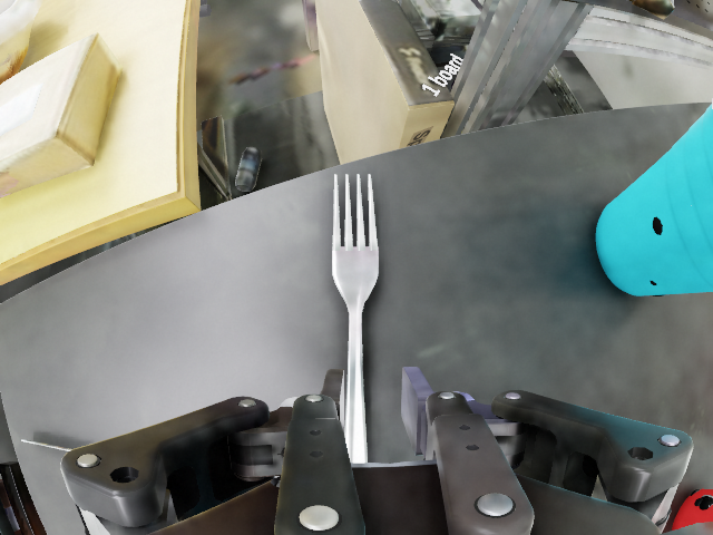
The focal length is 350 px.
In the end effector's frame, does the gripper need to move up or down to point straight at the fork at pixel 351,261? up
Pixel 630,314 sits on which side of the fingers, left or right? right
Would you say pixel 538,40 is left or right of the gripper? right
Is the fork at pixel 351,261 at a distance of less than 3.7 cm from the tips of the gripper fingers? no
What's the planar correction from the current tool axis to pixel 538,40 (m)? right: 0.118 m, then up: 0.207 m
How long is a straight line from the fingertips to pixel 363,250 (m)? approximately 0.068 m
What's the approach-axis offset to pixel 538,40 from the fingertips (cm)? approximately 4.3 cm
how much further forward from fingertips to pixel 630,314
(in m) approximately 0.033 m
